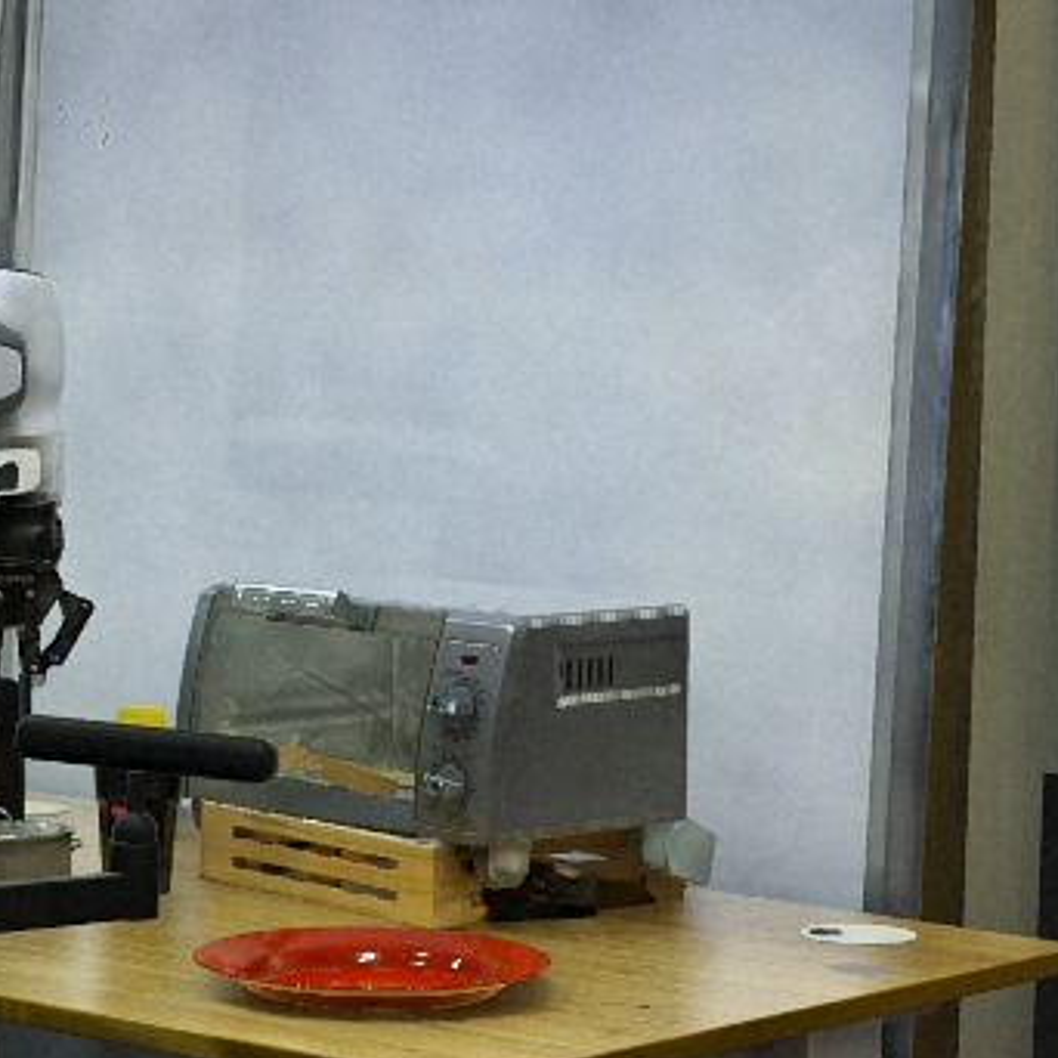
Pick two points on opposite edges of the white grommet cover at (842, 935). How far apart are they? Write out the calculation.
Real size ≈ 9.2 cm
Opposite edges: (802, 935), (918, 935)
Size in the image = 918 − 802 = 116 px
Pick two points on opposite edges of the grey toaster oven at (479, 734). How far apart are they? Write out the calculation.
Real size ≈ 43.9 cm
Opposite edges: (176, 704), (686, 755)
Size in the image = √((686 − 176)² + (755 − 704)²) = 513 px
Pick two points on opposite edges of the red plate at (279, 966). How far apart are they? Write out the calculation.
Real size ≈ 24.9 cm
Opposite edges: (201, 968), (549, 968)
Size in the image = 549 − 201 = 348 px
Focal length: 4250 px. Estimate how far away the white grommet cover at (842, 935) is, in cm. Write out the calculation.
Distance from the camera = focal length × real size / size in the image = 4250 × 9.2 / 116 = 337.1 cm
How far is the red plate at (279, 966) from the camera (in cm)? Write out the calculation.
Distance from the camera = focal length × real size / size in the image = 4250 × 24.9 / 348 = 304.1 cm
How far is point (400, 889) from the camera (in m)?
3.33
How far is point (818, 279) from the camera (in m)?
3.52
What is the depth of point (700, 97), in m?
3.59
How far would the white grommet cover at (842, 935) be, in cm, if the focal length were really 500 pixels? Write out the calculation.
Distance from the camera = focal length × real size / size in the image = 500 × 9.2 / 116 = 39.7 cm
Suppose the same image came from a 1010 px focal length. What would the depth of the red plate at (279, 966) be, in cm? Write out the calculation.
Distance from the camera = focal length × real size / size in the image = 1010 × 24.9 / 348 = 72.3 cm
